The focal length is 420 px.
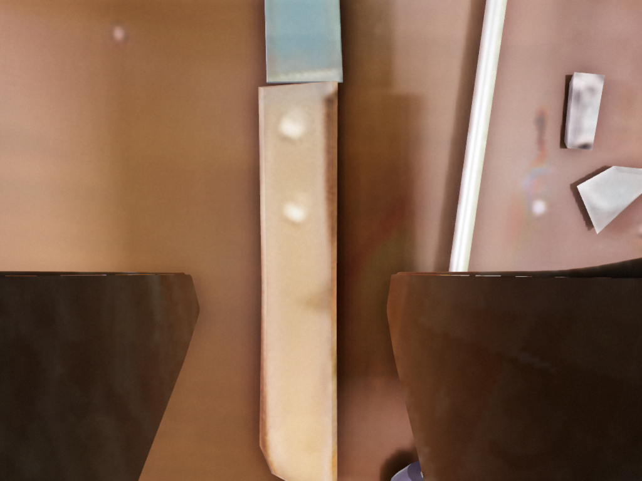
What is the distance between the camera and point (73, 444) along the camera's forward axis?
51 millimetres

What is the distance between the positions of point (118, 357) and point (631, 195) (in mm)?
125

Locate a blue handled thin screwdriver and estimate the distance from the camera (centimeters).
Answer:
(469, 165), 10.2 centimeters

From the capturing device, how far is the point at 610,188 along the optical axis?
10.9 cm

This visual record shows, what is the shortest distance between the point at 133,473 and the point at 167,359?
0.063ft

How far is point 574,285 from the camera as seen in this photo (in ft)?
0.094

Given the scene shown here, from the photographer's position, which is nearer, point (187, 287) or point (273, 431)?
point (187, 287)

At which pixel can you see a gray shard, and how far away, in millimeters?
[615,184], 109 millimeters

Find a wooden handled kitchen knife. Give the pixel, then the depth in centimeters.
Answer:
[287,305], 10.9 centimeters

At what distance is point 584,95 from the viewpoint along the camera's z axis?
105mm

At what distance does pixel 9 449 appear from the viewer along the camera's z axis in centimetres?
4.1

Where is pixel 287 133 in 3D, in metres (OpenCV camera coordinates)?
(-0.008, -0.026, 0.102)

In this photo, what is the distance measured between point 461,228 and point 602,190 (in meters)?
0.041

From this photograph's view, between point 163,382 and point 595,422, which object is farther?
point 163,382

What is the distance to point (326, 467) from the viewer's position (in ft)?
0.381

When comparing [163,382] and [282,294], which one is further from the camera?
[282,294]

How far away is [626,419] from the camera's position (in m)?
0.024

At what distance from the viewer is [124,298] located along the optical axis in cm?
6.2

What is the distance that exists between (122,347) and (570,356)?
0.058 metres

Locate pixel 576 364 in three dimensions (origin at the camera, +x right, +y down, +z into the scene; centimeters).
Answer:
(1.8, 0.9, 2.9)
